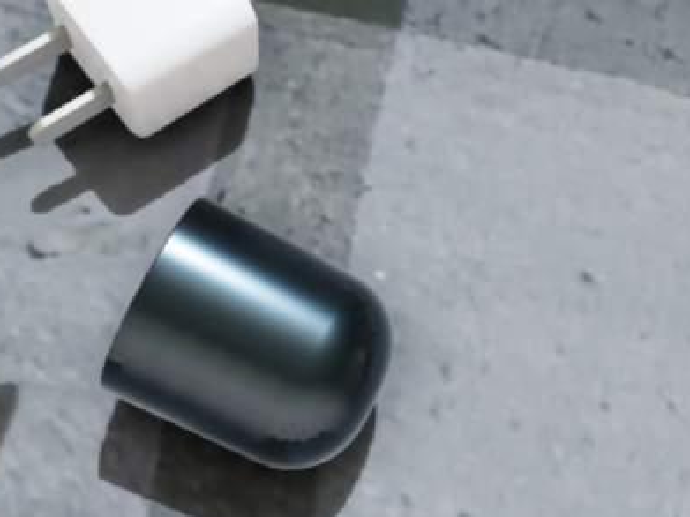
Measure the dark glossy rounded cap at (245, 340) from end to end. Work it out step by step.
True size ≈ 4.1 cm
Edges: (141, 286), (372, 407)
Size in the image = √((372 - 141)² + (407 - 286)²) = 261 px
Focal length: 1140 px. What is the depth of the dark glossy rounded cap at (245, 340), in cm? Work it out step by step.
Depth = focal length · true size / size in the image = 1140 · 4.1 / 261 = 17.9 cm
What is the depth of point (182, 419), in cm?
18.7
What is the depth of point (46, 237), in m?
0.207
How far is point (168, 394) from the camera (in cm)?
18.3
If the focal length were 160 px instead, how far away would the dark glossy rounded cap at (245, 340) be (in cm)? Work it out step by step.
Depth = focal length · true size / size in the image = 160 · 4.1 / 261 = 2.5 cm
